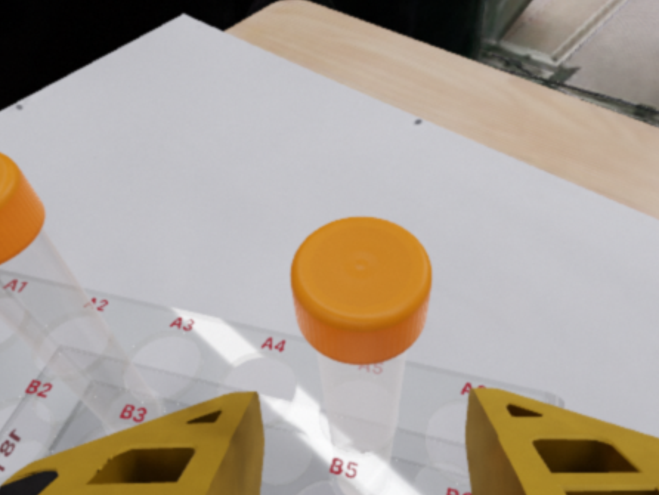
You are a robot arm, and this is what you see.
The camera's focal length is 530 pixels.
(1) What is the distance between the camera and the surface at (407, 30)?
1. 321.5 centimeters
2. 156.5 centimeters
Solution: 2
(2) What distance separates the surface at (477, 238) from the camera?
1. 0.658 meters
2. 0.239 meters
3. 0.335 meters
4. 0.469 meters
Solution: 2
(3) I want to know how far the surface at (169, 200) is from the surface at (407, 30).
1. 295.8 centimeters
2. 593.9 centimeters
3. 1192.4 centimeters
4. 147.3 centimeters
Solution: 4
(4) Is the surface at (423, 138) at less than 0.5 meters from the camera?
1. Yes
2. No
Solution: 1
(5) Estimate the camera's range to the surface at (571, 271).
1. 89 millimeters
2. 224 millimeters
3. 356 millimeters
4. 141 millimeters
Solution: 2
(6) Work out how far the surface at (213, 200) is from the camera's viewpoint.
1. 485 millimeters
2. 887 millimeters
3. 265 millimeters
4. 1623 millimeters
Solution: 3
